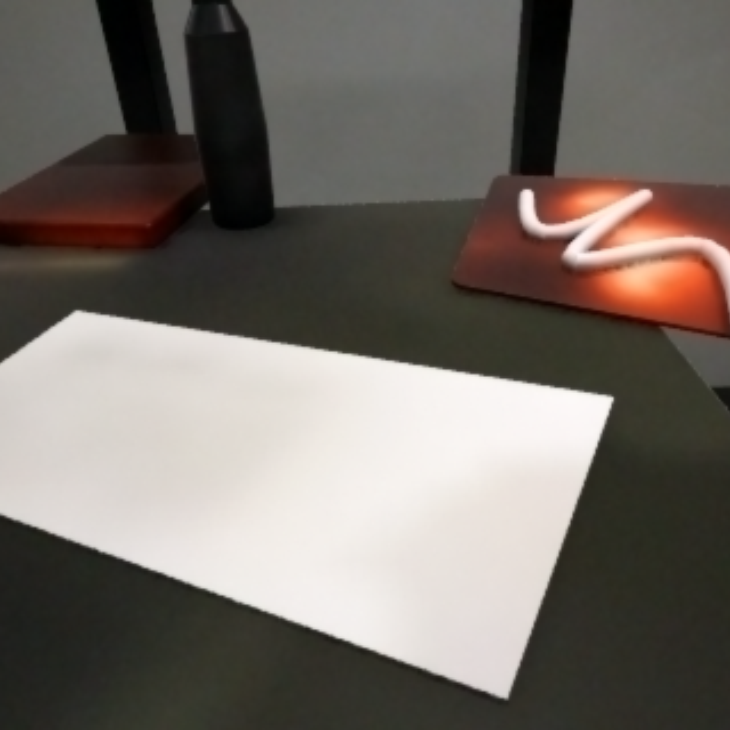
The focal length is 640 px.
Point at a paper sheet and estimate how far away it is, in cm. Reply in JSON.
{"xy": [366, 548], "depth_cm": 19.5}
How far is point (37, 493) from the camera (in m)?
0.222
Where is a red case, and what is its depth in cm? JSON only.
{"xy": [131, 172], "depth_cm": 51.2}
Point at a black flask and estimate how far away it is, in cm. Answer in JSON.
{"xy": [224, 39], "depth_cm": 38.1}
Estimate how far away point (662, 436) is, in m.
0.237
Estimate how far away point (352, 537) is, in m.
0.199
